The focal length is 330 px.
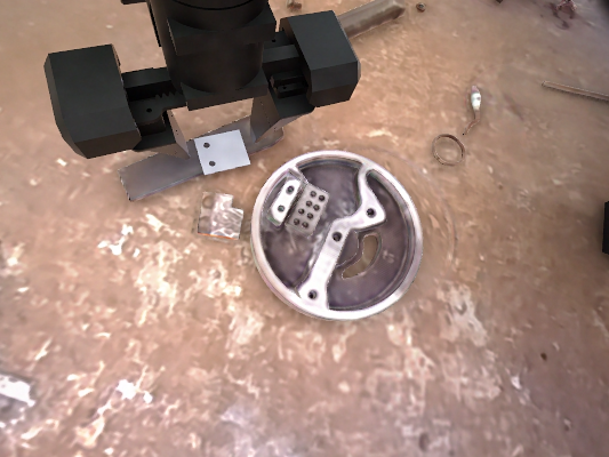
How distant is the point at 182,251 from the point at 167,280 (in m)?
0.026

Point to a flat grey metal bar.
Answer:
[159,166]

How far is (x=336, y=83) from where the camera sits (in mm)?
219

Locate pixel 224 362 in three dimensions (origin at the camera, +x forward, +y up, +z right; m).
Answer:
(0.256, -0.104, -0.062)

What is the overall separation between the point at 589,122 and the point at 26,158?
586 millimetres

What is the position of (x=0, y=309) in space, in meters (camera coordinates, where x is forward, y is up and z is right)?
(0.232, -0.059, -0.223)

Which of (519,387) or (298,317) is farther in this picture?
(519,387)

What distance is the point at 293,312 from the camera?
10.96 inches

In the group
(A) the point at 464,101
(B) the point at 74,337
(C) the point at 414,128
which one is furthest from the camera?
(A) the point at 464,101

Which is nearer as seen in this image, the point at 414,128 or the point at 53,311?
the point at 53,311

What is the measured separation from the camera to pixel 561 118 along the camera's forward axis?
405mm

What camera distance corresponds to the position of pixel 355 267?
11.85 inches

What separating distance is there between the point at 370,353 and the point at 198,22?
0.259m

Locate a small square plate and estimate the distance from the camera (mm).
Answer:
(222, 145), 301 mm

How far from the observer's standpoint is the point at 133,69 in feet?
1.026

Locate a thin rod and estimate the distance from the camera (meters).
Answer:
(550,86), 0.411 meters

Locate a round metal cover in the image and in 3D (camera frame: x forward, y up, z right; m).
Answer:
(302,210), at (0.286, 0.015, -0.003)

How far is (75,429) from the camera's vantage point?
0.737 feet

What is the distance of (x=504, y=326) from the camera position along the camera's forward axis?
314 millimetres

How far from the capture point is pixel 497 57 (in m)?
0.414

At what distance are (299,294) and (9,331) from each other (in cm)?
21.6
